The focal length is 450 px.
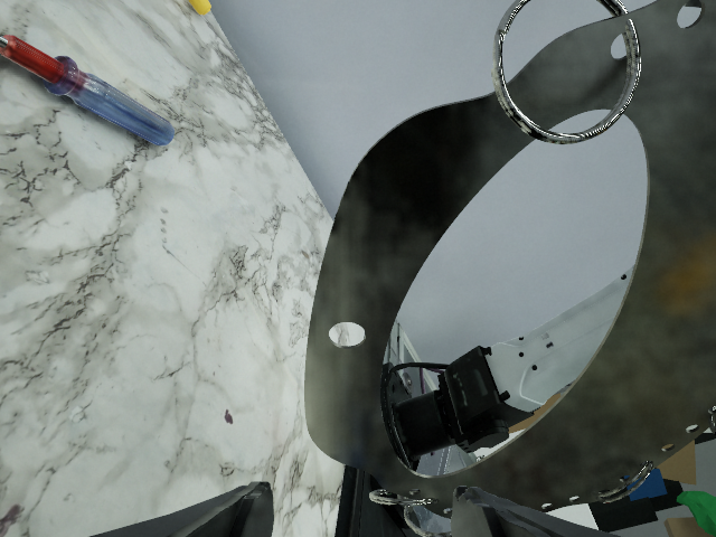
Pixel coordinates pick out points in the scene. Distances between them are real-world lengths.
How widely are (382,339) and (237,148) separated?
17.31 inches

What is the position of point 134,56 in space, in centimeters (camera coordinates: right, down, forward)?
(-19.0, -18.0, 38.1)

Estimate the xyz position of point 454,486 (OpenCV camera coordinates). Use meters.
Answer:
(0.031, 0.070, 0.145)

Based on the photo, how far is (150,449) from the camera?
233 mm

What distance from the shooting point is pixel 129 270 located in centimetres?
27.2

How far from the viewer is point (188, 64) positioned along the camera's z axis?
47.1 cm

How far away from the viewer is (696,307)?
0.331 feet

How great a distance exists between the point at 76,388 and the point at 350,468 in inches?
11.46

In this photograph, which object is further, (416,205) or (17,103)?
(17,103)

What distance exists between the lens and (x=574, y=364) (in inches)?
16.14

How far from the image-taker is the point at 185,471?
0.810 feet

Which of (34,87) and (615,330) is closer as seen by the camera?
(615,330)

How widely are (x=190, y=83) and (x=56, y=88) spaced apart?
0.681 ft

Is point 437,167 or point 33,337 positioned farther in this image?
point 33,337

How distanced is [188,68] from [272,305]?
0.266m

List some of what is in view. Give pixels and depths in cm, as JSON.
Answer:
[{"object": "flat ring shaped plate", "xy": [659, 364], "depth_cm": 11.2}]

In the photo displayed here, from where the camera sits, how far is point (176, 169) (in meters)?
0.366

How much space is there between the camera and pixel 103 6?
37.0cm
